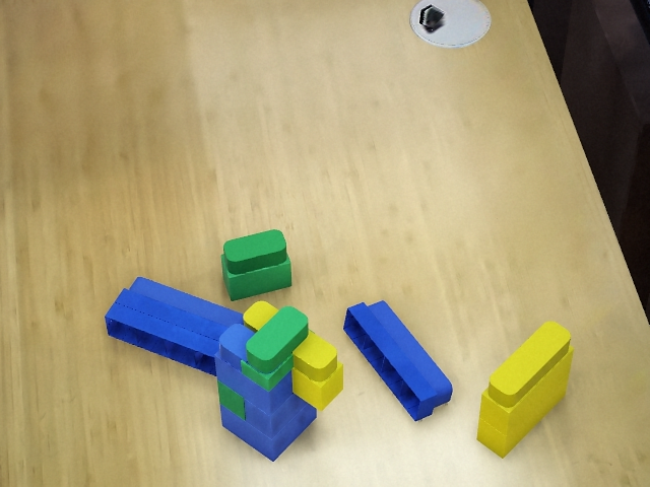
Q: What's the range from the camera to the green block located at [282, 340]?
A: 1.3 meters
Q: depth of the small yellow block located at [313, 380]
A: 1.3 meters
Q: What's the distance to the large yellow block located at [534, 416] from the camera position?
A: 1.4 meters
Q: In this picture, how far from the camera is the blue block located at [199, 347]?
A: 1.5 meters
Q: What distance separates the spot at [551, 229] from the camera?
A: 1.6 meters
